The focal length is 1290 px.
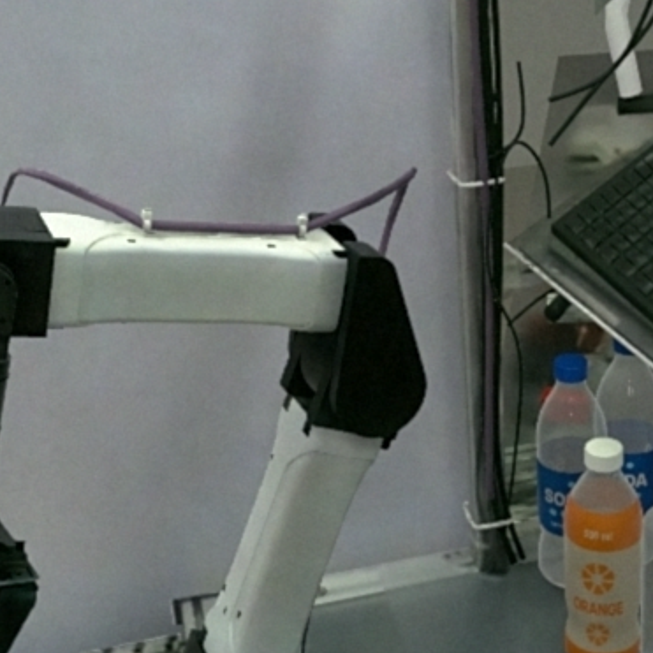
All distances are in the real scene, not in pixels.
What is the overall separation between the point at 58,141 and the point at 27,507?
0.340 meters

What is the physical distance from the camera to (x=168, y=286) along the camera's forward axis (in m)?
0.761

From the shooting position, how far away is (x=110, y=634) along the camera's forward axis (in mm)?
1251

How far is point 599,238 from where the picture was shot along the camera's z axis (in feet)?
3.664

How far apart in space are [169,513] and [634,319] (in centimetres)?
47.2

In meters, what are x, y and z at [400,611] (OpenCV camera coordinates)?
(0.069, 0.264, 1.203)

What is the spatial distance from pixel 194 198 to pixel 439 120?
0.721ft

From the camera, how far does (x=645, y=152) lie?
1.316 m

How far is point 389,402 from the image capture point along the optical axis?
822mm

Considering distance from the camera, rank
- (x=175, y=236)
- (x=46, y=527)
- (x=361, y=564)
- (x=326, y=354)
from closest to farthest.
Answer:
1. (x=175, y=236)
2. (x=326, y=354)
3. (x=46, y=527)
4. (x=361, y=564)

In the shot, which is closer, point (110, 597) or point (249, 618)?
point (249, 618)

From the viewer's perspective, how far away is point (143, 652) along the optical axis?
122.0cm

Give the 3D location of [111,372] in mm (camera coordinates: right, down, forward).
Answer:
(-187, 40, 1142)

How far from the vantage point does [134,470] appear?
118.5cm

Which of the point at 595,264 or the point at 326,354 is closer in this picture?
the point at 326,354

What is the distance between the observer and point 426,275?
1163 millimetres

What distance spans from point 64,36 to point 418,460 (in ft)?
1.681
